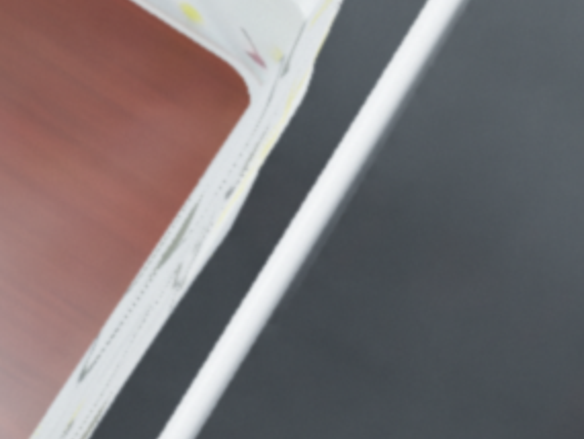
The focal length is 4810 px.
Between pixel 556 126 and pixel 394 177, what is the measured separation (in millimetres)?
181

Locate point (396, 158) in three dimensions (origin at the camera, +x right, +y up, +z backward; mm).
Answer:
(107, 62, -4912)

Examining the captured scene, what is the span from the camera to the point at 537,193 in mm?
4926

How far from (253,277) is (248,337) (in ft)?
5.907

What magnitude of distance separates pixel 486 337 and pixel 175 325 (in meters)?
0.318

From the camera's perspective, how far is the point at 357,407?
4829 mm

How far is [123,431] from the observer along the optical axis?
478.3cm

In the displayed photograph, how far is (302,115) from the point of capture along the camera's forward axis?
16.106 feet

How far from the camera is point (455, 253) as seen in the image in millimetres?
4893

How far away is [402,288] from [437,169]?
133mm

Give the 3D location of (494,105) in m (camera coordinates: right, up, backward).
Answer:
(0.209, 0.117, -4.947)

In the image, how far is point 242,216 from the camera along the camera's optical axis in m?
4.868

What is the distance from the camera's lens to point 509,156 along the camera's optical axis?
16.184 feet

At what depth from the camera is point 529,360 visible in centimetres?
487.3

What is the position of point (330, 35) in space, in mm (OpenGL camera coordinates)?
(40, 188, -4939)

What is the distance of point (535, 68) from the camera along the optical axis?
4.966 m
